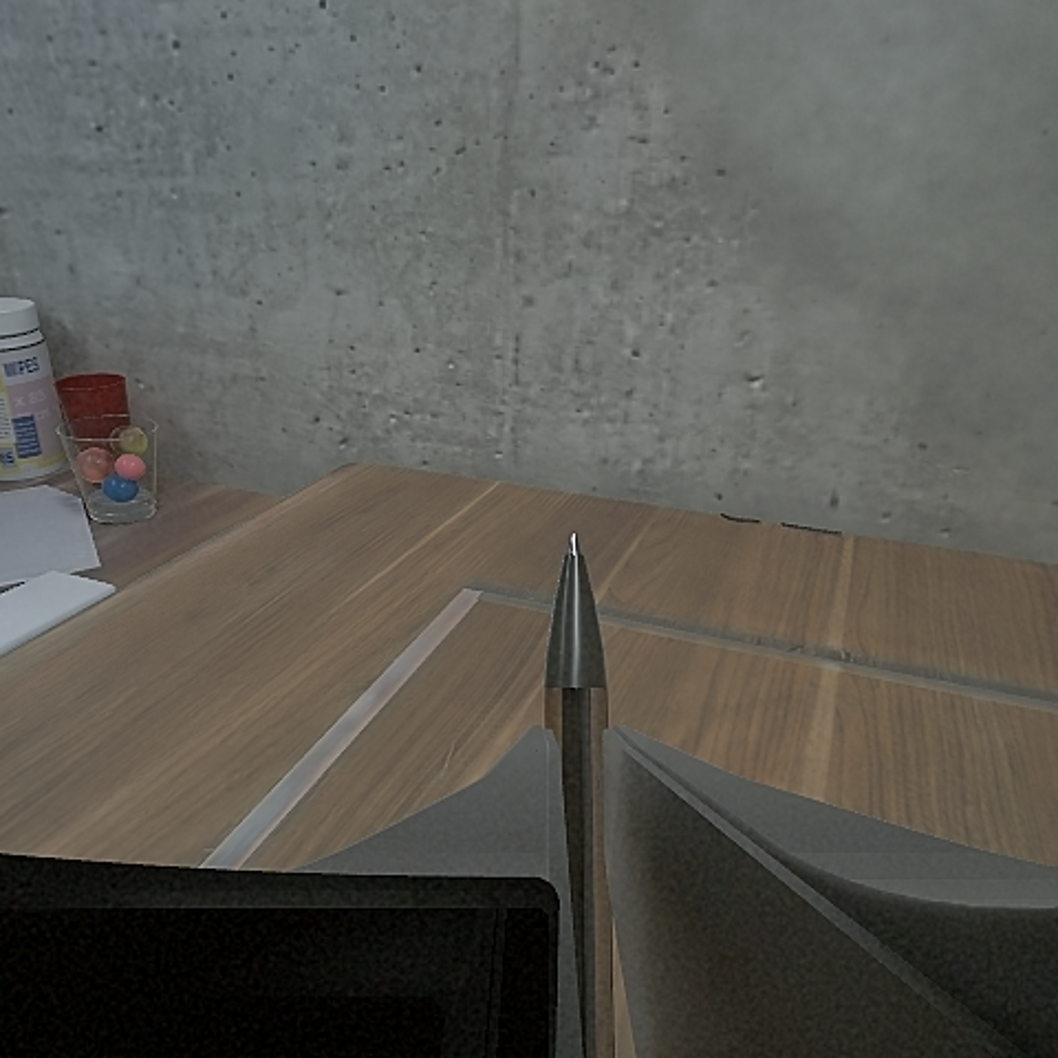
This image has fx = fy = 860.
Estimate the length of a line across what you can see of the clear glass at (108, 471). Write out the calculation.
True size: about 12.7 cm
Edge pixels: (108, 414), (108, 522)
Size in the image = 522 - 414 = 108 px
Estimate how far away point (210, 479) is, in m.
1.06
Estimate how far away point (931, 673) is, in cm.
56.7
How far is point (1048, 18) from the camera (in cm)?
59.6
